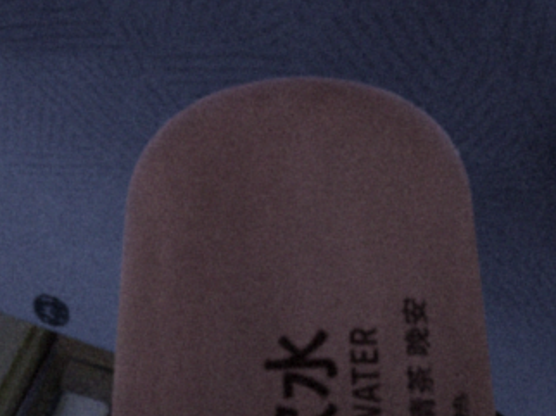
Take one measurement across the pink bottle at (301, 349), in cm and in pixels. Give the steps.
Real size ~ 5.3 cm
Opposite edges: (116, 349), (488, 349)
Apparent size = 488 - 116 = 372 px
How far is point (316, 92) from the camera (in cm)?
8.6
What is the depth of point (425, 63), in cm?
19.9
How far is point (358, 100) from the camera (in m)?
0.086
